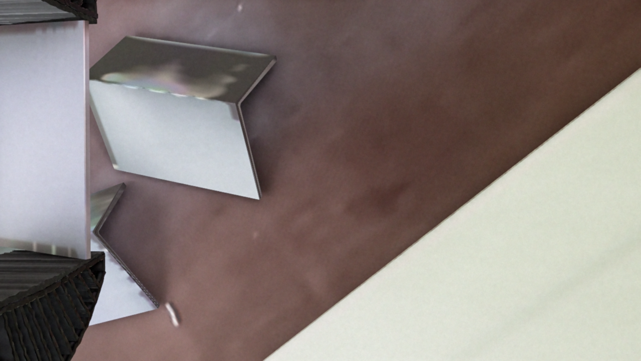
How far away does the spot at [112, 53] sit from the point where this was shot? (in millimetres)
237
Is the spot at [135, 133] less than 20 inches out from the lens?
yes
